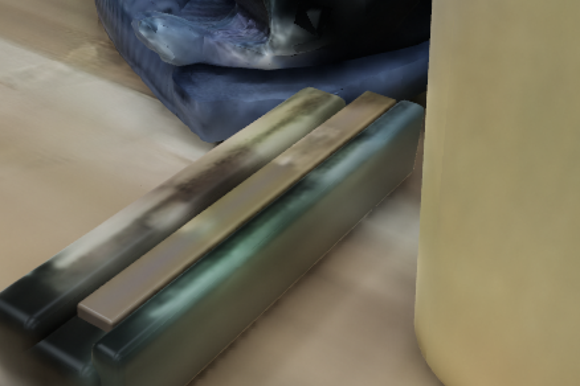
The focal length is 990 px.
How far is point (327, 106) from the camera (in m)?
0.31
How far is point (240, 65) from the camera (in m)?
0.33
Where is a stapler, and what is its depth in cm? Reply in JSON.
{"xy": [66, 325], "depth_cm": 22.4}
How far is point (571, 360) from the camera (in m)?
0.21
